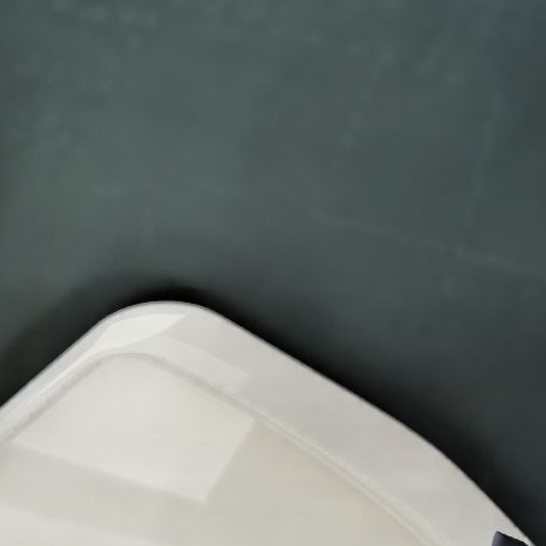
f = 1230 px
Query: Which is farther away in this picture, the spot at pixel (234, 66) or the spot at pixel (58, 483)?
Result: the spot at pixel (58, 483)
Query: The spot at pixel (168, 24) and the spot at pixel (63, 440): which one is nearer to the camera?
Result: the spot at pixel (168, 24)
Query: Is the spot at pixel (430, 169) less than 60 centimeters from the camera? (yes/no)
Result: yes
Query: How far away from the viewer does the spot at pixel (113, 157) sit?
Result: approximately 22.9 centimeters
